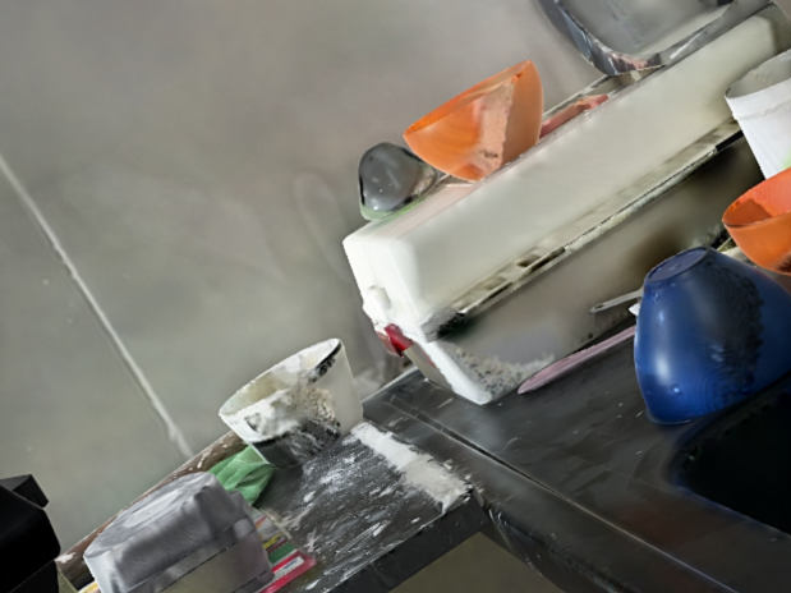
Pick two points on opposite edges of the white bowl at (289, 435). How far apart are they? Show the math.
True size ≈ 10.3 cm
Edges: (245, 440), (352, 376)
Apparent size = √((352 - 245)² + (440 - 376)²) = 125 px
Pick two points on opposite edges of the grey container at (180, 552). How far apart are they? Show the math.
True size ≈ 11.1 cm
Edges: (98, 585), (255, 523)
Apparent size = √((255 - 98)² + (585 - 523)²) = 169 px
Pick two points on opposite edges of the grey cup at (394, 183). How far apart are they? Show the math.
True size ≈ 6.2 cm
Edges: (375, 144), (406, 206)
Apparent size = √((406 - 375)² + (206 - 144)²) = 69 px
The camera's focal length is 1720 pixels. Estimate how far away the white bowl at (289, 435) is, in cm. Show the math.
Depth = focal length · true size / apparent size = 1720 · 10.3 / 125 = 141.7 cm
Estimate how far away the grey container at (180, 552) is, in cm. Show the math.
Depth = focal length · true size / apparent size = 1720 · 11.1 / 169 = 113.0 cm
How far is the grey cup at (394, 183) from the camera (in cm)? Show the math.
Depth = focal length · true size / apparent size = 1720 · 6.2 / 69 = 154.6 cm
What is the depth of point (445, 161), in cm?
136.2
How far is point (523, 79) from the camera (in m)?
1.343
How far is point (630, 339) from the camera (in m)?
1.328
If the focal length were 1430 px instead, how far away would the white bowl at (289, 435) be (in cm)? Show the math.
Depth = focal length · true size / apparent size = 1430 · 10.3 / 125 = 117.8 cm
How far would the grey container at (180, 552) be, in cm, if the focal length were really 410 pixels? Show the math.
Depth = focal length · true size / apparent size = 410 · 11.1 / 169 = 26.9 cm
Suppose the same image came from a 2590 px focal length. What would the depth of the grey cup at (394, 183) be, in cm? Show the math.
Depth = focal length · true size / apparent size = 2590 · 6.2 / 69 = 232.7 cm
